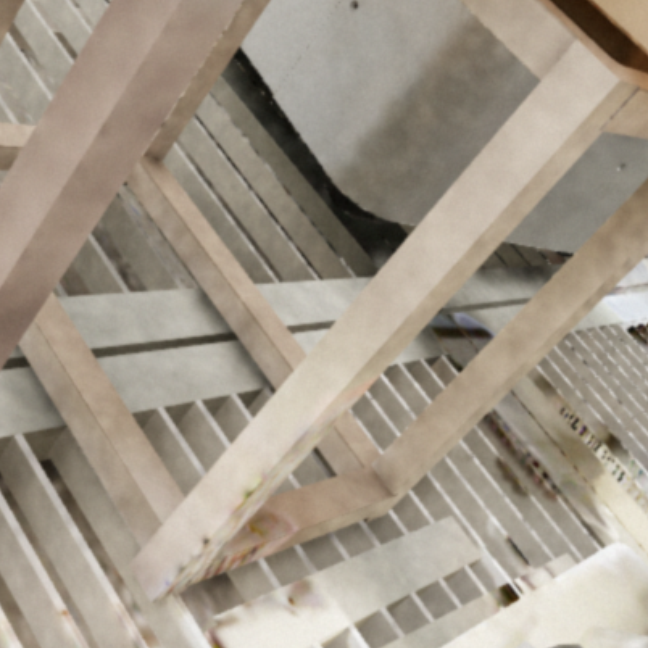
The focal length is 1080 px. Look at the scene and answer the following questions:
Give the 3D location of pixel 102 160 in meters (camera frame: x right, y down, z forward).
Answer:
(-0.070, -0.052, 0.338)

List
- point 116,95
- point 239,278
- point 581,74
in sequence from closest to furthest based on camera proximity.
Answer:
point 116,95, point 581,74, point 239,278

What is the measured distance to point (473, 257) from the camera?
442mm

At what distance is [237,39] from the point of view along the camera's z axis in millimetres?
769

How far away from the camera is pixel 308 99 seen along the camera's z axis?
0.92 metres

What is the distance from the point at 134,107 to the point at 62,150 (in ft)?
0.09

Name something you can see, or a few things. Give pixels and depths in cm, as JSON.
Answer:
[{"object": "stand", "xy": [366, 339], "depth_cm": 46.5}]

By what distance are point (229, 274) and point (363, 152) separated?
183 millimetres

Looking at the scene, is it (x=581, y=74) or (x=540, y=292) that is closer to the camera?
(x=581, y=74)

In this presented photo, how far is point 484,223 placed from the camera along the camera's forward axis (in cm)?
42.7

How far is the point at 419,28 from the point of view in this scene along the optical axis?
83.9 cm

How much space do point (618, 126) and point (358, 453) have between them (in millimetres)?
339

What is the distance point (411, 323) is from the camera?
460 mm

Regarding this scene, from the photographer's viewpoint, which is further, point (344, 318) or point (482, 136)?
point (482, 136)

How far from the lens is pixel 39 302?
1.227 feet

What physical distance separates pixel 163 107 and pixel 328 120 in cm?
57.5

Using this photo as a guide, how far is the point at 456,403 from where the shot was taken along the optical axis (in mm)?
663

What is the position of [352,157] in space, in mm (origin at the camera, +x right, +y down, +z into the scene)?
(23, -137, 883)
